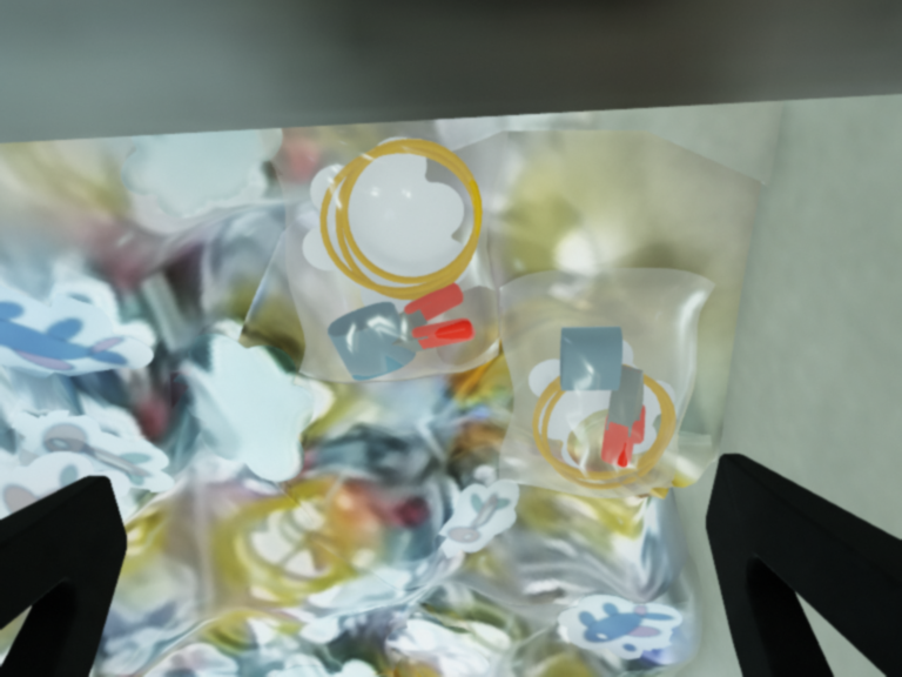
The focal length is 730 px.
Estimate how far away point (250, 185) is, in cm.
18.9
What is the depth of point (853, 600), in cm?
7.2
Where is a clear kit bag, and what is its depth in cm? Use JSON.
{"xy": [614, 434], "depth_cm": 22.6}
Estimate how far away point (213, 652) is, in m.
0.306
